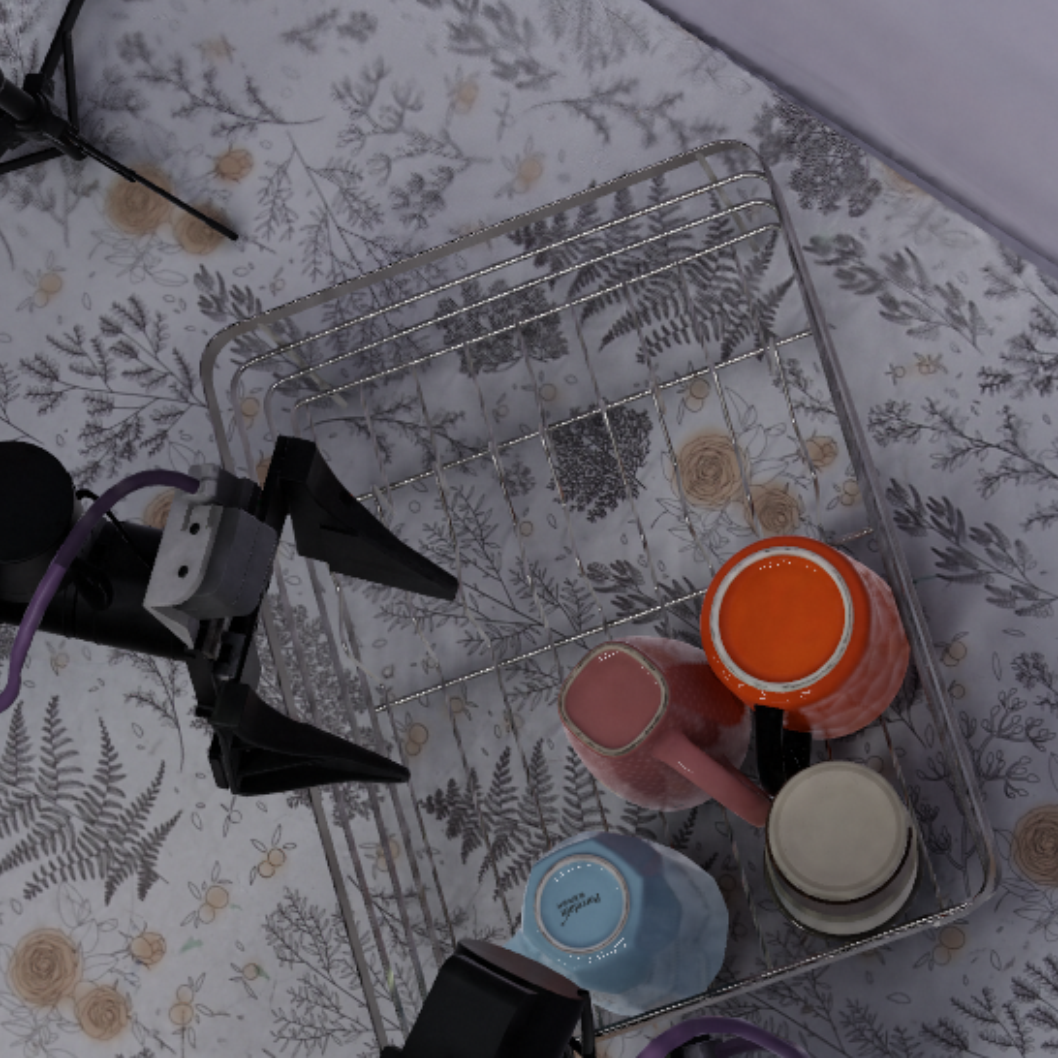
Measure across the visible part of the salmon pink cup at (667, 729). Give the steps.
True span ≈ 8.5 cm
Edges: (655, 809), (682, 641)
Apparent span = √((682 - 655)² + (809 - 641)²) = 170 px
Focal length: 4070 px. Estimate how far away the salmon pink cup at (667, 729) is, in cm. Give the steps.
Depth = focal length × true span / apparent span = 4070 × 8.5 / 170 = 203.5 cm
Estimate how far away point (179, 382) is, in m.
2.16
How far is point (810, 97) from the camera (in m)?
2.11
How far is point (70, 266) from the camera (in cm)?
219.5
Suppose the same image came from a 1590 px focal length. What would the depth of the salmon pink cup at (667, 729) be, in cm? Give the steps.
Depth = focal length × true span / apparent span = 1590 × 8.5 / 170 = 79.5 cm
